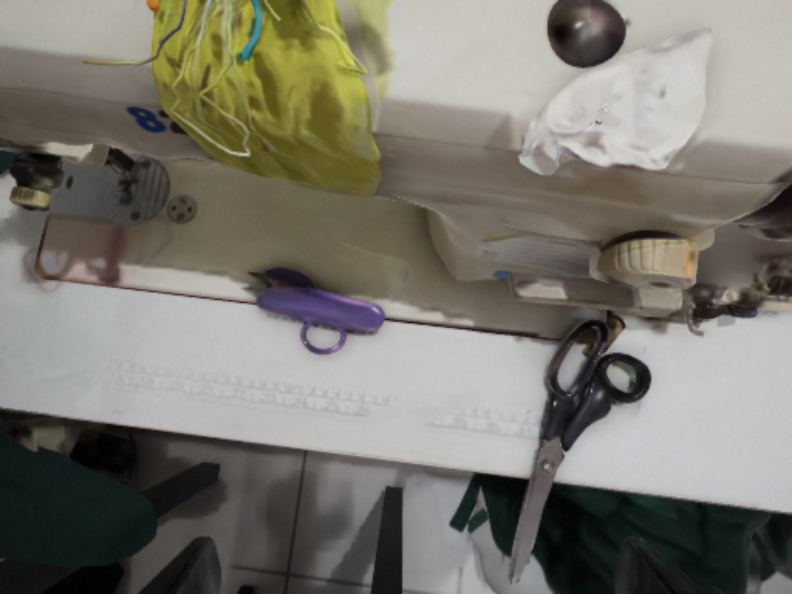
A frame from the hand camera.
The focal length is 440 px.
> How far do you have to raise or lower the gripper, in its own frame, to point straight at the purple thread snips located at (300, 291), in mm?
In the end effector's frame, the vertical correction needed to align with the purple thread snips located at (300, 291) is 51 mm down.
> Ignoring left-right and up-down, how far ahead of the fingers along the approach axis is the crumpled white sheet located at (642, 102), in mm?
The fingertips would come level with the crumpled white sheet after a forward move of 105 mm.
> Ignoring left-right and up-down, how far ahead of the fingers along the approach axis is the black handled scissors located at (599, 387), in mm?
The fingertips would come level with the black handled scissors after a forward move of 225 mm.
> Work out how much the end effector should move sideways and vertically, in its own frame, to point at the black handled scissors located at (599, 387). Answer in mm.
To center the black handled scissors located at (599, 387) on the tool axis, the gripper moves 156 mm to the right and 115 mm down.
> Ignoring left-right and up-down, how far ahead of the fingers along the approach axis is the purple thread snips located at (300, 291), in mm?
The fingertips would come level with the purple thread snips after a forward move of 266 mm.
